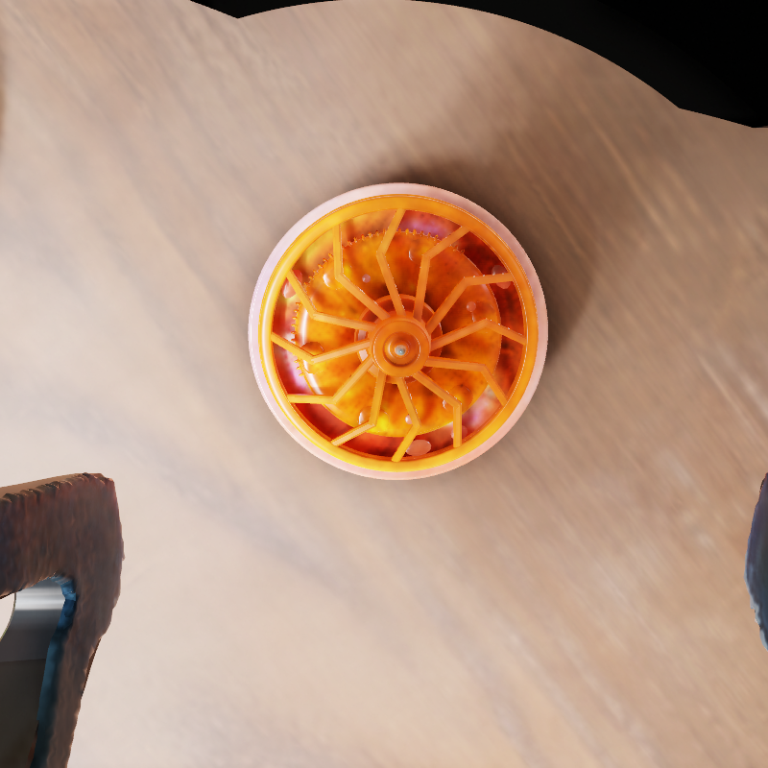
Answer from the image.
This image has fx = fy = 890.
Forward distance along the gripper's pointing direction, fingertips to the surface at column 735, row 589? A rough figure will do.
7 centimetres
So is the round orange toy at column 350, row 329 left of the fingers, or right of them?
left
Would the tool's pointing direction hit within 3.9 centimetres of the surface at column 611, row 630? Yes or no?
no
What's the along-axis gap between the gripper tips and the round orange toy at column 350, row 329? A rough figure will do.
5 centimetres
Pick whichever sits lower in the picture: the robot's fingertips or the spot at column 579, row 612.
the spot at column 579, row 612
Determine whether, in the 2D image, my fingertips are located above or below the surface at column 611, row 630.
above
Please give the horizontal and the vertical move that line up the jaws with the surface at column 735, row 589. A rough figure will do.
right: 7 centimetres, then down: 5 centimetres
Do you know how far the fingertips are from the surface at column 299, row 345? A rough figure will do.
6 centimetres
